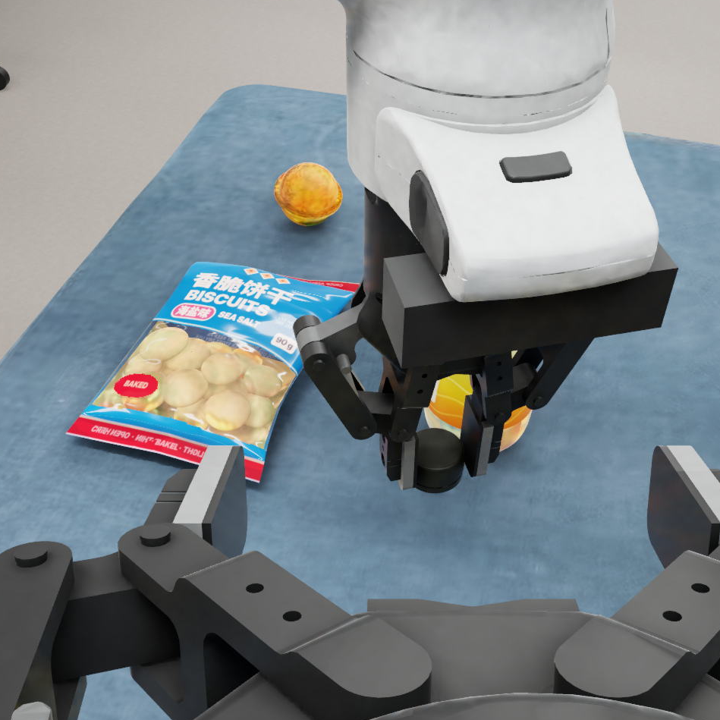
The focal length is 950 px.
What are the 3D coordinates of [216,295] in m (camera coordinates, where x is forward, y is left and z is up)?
(0.632, 0.095, 0.043)

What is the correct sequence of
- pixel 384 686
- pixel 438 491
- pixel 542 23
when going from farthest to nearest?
1. pixel 438 491
2. pixel 542 23
3. pixel 384 686

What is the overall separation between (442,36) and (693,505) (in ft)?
0.537

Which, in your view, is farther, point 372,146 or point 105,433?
point 105,433

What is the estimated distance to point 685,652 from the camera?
0.112 meters

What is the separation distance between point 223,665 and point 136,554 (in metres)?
0.025

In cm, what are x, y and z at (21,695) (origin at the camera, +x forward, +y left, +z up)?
(12.0, 4.2, -4.2)

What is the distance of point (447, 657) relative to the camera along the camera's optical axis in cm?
12.6

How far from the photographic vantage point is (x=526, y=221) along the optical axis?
0.891ft

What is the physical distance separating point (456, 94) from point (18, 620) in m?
0.203

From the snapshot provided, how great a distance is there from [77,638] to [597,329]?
20.6cm

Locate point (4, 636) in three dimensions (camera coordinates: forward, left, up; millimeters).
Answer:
(131, 48, -38)

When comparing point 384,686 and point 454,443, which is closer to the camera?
point 384,686

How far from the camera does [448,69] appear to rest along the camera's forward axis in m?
0.278

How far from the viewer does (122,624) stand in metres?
0.152

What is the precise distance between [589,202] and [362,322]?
0.124 m

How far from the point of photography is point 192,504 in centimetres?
17.0

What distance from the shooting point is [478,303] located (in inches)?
11.33

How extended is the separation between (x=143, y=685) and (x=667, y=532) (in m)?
0.102

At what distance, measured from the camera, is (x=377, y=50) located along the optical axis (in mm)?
290

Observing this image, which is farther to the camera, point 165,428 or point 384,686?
point 165,428

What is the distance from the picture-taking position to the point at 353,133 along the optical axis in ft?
1.057

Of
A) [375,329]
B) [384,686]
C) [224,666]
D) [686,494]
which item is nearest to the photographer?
[384,686]
